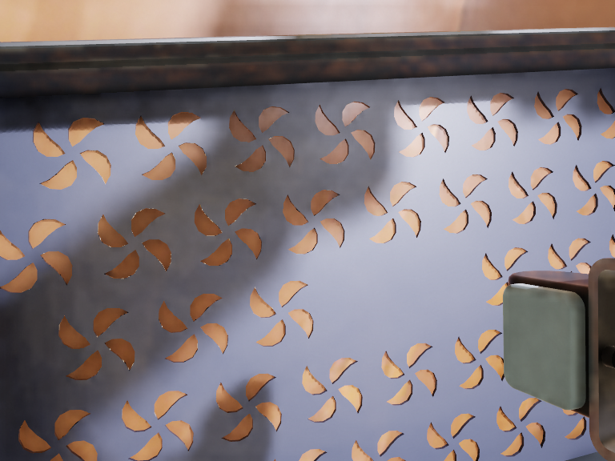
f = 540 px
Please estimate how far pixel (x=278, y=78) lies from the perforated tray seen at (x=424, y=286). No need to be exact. 4 in
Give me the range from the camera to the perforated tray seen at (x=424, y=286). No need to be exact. 9 in
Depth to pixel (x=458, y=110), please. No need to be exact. 9 in
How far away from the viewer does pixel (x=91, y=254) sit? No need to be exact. 8 in
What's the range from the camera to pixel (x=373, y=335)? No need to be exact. 9 in
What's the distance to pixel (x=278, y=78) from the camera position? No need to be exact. 8 in
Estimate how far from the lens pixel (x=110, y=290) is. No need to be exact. 8 in
